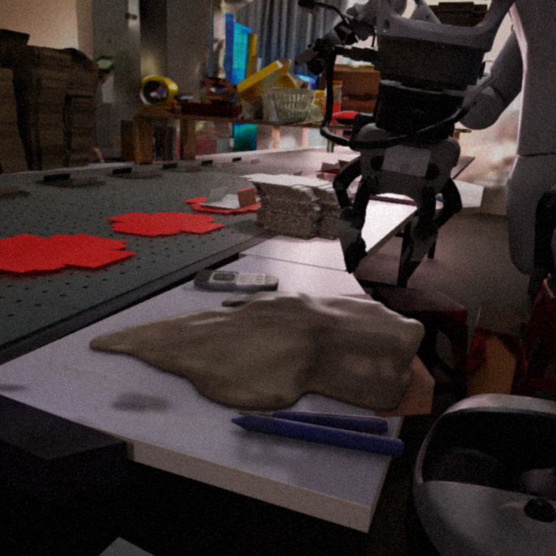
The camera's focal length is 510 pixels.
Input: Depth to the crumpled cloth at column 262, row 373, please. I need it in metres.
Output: Measured from the camera, the crumpled cloth at column 262, row 373 is 0.380 m away.
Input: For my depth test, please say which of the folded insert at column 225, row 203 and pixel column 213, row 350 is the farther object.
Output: Between the folded insert at column 225, row 203 and pixel column 213, row 350, the more distant from the lens is the folded insert at column 225, row 203.
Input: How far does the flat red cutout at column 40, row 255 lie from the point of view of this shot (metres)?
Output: From the viewpoint of this photo, the flat red cutout at column 40, row 255 is 0.654 m away.
